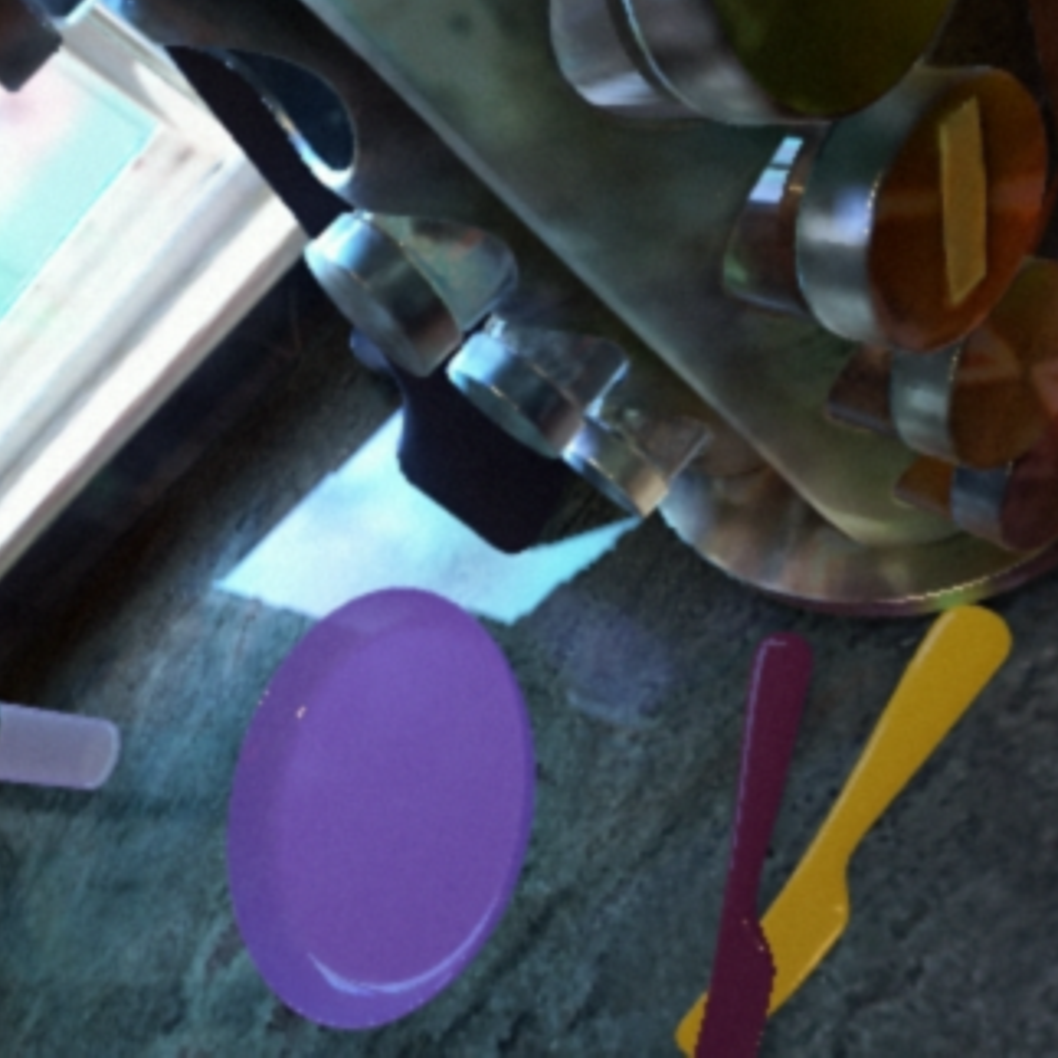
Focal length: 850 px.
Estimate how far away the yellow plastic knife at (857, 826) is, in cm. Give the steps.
Physical size: about 13.3 cm
Edges: (775, 965), (988, 609)
Size in pixels = sqrt((988 - 775)^2 + (965 - 609)^2) = 415 px
Depth = focal length * physical size / size in pixels = 850 * 13.3 / 415 = 27.2 cm
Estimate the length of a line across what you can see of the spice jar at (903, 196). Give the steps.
Physical size: about 4.8 cm
Edges: (776, 154), (1031, 239)
Size in pixels = sqrt((1031 - 776)^2 + (239 - 154)^2) = 269 px
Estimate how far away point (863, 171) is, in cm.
12.7
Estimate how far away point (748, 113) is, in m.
0.104
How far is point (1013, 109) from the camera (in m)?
0.133
